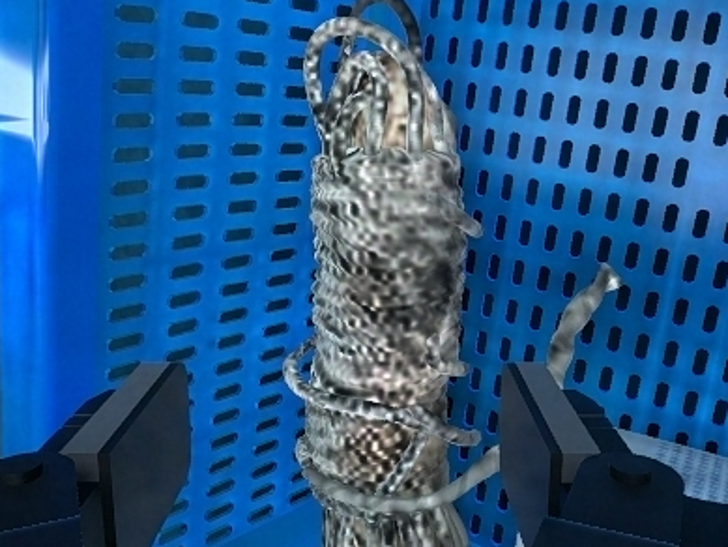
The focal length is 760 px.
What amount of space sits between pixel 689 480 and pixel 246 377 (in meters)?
0.122

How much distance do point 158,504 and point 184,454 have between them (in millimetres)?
15

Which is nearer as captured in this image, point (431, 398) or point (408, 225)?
point (408, 225)

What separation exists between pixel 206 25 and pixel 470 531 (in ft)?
0.623

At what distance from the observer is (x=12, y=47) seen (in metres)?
0.154

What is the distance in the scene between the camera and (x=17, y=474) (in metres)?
0.089

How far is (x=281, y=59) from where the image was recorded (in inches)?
7.84

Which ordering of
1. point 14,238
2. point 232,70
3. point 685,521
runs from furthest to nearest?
point 232,70, point 14,238, point 685,521

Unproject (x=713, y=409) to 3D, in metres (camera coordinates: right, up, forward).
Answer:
(0.092, -0.036, 0.198)

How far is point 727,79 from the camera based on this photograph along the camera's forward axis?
185mm

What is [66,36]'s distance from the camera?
0.153 m

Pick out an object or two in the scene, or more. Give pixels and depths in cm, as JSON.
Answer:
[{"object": "blue basket", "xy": [53, 4], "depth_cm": 14.9}, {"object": "rope", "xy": [405, 285], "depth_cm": 19.6}]

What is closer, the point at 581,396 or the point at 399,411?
the point at 581,396

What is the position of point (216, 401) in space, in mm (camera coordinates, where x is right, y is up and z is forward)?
(-42, -36, 216)

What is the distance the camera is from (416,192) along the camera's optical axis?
18.9 cm

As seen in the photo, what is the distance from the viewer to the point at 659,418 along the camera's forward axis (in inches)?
8.09

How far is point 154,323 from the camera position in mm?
192

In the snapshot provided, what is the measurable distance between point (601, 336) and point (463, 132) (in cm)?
7.1
